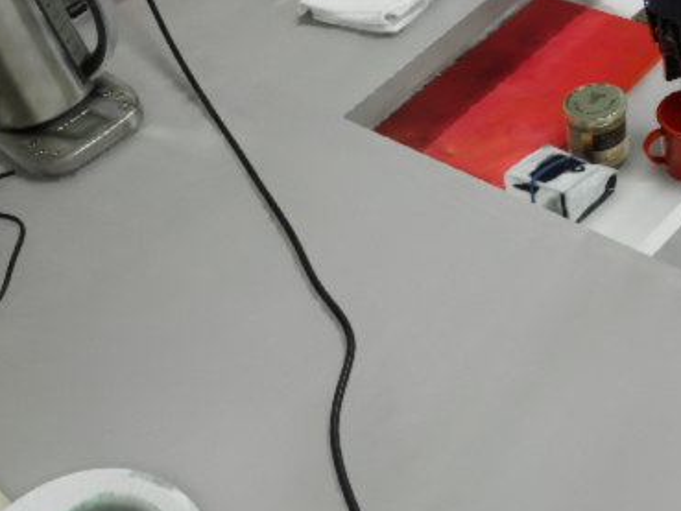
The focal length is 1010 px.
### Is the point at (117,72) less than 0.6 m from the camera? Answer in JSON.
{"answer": false}

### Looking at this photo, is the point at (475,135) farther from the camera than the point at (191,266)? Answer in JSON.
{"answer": true}

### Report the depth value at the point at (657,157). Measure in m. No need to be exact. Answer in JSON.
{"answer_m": 1.2}

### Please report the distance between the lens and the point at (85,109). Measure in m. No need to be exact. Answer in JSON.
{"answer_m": 1.3}

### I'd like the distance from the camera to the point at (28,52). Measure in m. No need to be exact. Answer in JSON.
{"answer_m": 1.2}

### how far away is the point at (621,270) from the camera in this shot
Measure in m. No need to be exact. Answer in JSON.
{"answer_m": 0.9}

